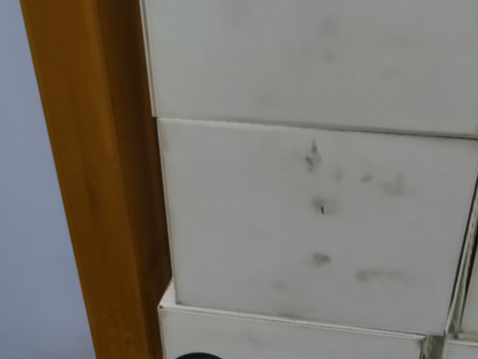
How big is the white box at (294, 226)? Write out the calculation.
Actual span ≈ 28.6 cm
Endpoints: (166, 221), (470, 233)
Apparent span = √((470 - 166)² + (233 - 221)²) = 304 px
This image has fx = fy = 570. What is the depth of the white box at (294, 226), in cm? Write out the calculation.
Depth = focal length · actual span / apparent span = 570 · 28.6 / 304 = 53.6 cm
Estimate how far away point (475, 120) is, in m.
0.456
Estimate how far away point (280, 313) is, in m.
0.597
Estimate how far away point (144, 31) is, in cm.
47.2
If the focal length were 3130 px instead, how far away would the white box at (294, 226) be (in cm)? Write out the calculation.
Depth = focal length · actual span / apparent span = 3130 · 28.6 / 304 = 294.5 cm
